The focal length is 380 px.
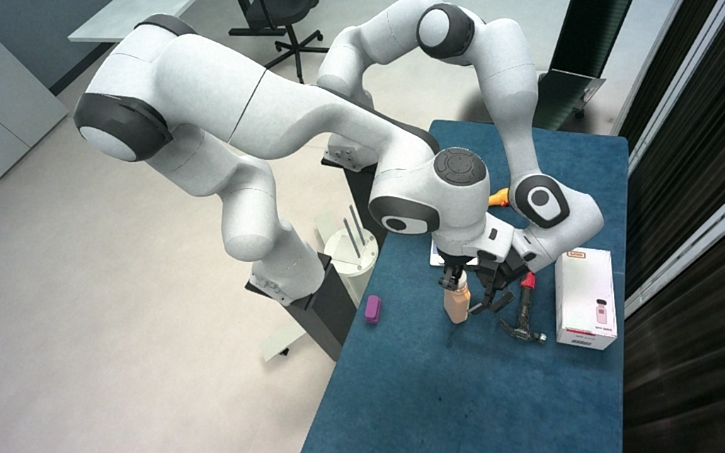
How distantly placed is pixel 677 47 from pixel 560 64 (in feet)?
2.139

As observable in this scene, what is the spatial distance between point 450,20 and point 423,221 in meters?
0.445

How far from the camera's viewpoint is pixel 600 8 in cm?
153.4

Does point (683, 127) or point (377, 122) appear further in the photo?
point (683, 127)

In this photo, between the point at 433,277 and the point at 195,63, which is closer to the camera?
the point at 195,63

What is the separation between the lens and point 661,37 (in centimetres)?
141.6

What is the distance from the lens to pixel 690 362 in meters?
0.795

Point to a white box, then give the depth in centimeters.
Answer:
[584,287], 83.6 centimeters

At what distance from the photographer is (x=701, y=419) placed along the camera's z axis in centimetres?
77.0

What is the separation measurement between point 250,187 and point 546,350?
0.741 meters

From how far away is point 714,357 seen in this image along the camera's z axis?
73.0 centimetres

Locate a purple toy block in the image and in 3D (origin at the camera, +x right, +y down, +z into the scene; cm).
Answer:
(372, 315), at (2.5, 22.0, 94.0)

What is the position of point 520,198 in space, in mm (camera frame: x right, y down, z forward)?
(320, -57, 770)

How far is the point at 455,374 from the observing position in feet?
2.835

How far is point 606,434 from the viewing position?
2.460 ft

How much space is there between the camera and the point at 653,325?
92.4 cm

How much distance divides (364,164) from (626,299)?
2.840 ft

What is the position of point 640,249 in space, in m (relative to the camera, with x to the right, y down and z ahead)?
(0.769, 0.064, 1.050)

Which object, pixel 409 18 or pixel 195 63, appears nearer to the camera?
pixel 195 63
